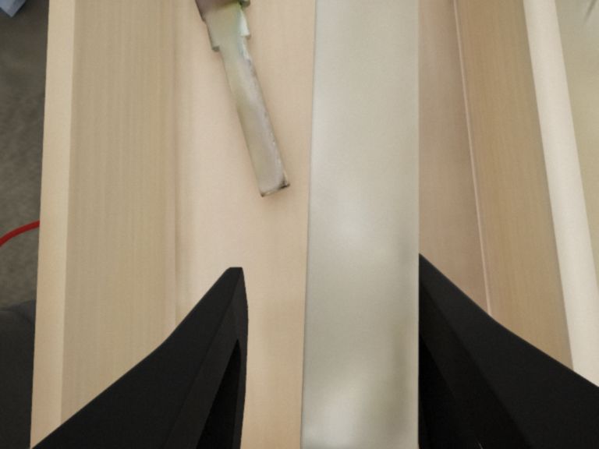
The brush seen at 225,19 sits 275 millimeters from the camera.
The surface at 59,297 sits 165 millimeters from the camera.
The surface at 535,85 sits 160 millimeters from the camera.
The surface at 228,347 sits 95 millimeters from the camera.
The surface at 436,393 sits 100 millimeters from the camera.
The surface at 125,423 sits 64 millimeters from the camera.
